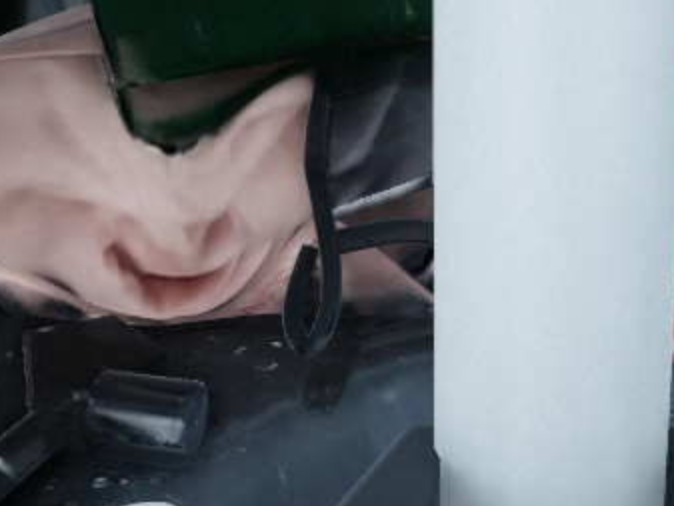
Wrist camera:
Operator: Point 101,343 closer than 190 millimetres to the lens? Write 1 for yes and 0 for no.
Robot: 0
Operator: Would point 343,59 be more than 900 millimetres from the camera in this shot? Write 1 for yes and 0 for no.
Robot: 0
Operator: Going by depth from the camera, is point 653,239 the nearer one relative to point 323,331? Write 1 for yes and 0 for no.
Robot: 1
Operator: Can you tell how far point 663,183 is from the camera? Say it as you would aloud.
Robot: seventy-four millimetres
